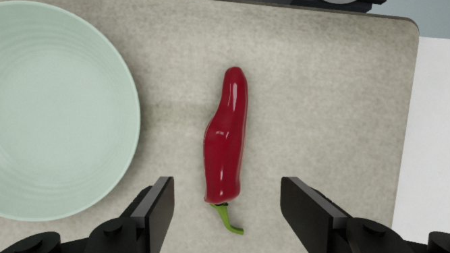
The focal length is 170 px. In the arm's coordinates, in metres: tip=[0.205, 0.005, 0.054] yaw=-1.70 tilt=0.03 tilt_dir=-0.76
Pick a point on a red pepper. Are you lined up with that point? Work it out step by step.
Red pepper: pixel (227, 179)
Spot straight below the gripper: (220, 163)
Error right in the picture ≈ 0.006 m
Error up in the picture ≈ -0.016 m
Picture right, in the arm's axes = (cos(yaw), sin(yaw)) = (cos(-1.70), sin(-1.70)) = (-0.129, -0.992)
Picture up, in the arm's axes = (-sin(yaw), cos(yaw)) = (0.992, -0.129)
Move = error right × picture right + error up × picture up = 0.006 × (-0.129, -0.992) + (-0.016) × (0.992, -0.129) = (-0.017, -0.004) m
New position = tip + move = (0.205, 0.005) + (-0.017, -0.004) = (0.188, 0.001) m
Distance to move = √((-0.017)² + (-0.004)²) = 0.017 m
Lined up (within 0.02 m)? 0.017 < 0.02, so yes
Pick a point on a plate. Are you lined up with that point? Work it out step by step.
Plate: pixel (61, 113)
Spot straight below the gripper: (220, 163)
Error right in the picture ≈ -0.164 m
Error up in the picture ≈ 0.044 m
Picture right, in the arm's axes = (cos(yaw), sin(yaw)) = (cos(-1.70), sin(-1.70)) = (-0.129, -0.992)
Picture up, in the arm's axes = (-sin(yaw), cos(yaw)) = (0.992, -0.129)
Move = error right × picture right + error up × picture up = -0.164 × (-0.129, -0.992) + 0.044 × (0.992, -0.129) = (0.065, 0.157) m
New position = tip + move = (0.205, 0.005) + (0.065, 0.157) = (0.270, 0.162) m
Distance to move = √(0.065² + 0.157²) = 0.170 m
Lined up (within 0.02 m)? 0.170 ≥ 0.02, so no
